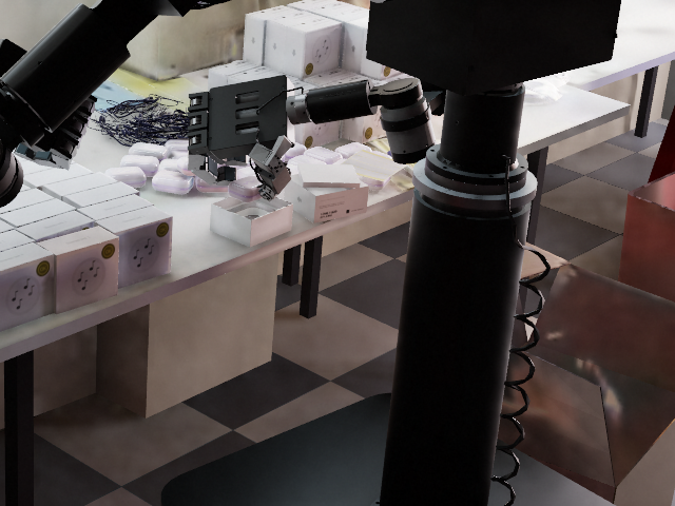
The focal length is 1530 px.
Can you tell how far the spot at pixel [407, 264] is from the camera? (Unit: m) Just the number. 2.07
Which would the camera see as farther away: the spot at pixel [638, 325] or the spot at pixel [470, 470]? spot at pixel [638, 325]
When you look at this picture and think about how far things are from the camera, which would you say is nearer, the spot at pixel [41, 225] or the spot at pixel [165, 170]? spot at pixel [41, 225]
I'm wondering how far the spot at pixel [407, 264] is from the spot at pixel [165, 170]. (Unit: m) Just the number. 0.57
